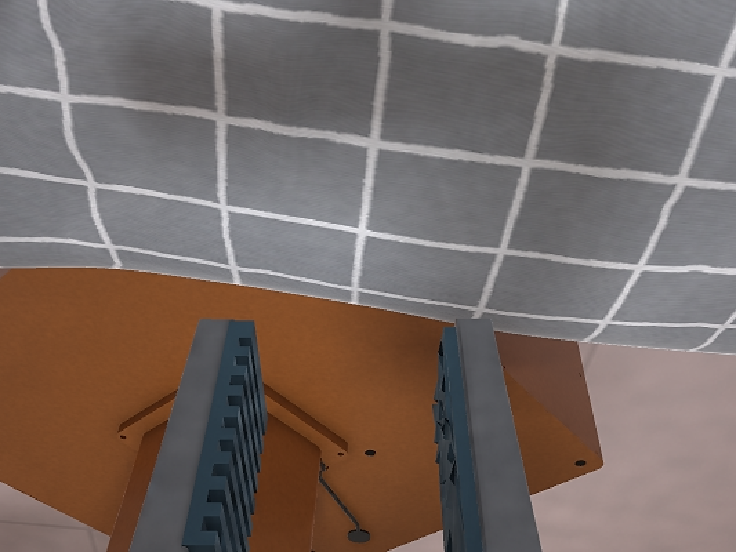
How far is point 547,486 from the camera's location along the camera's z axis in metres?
0.84

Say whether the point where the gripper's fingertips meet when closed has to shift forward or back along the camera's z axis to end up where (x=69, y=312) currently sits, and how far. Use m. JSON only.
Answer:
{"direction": "forward", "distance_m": 0.557}

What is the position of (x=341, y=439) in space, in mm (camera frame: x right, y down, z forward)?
(-27, 170, 796)

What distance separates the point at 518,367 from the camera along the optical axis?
0.74 m

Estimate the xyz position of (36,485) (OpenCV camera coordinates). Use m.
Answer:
(-0.380, 0.240, 0.883)

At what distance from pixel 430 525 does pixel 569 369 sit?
24.8cm

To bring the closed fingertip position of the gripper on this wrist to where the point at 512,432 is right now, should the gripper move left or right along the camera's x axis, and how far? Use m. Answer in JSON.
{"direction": "right", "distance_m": 0.024}

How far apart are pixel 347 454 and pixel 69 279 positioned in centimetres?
32.7

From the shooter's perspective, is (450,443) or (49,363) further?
(49,363)

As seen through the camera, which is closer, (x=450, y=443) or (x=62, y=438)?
(x=450, y=443)

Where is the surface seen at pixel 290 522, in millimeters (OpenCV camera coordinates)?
(-71, 227, 705)

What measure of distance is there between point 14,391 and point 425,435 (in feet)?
1.36

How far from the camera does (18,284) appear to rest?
2.192 feet

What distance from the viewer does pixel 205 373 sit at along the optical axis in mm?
115

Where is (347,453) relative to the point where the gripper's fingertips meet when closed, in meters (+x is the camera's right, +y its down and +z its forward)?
(-0.018, 0.168, 0.664)

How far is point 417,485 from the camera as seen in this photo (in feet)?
2.79

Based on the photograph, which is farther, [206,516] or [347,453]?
[347,453]

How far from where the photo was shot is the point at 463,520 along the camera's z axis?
9.6 cm

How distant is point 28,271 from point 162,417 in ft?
0.66

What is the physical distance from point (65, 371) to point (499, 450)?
28.17 inches

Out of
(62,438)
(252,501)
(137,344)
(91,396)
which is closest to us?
(252,501)

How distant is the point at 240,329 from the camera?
4.81 inches

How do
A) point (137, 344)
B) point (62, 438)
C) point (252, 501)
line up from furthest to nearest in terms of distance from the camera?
point (62, 438), point (137, 344), point (252, 501)

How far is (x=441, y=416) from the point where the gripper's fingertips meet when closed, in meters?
0.02

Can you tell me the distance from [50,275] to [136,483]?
0.713 ft

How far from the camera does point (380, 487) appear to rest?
856 mm

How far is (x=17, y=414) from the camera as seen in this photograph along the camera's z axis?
0.79 meters
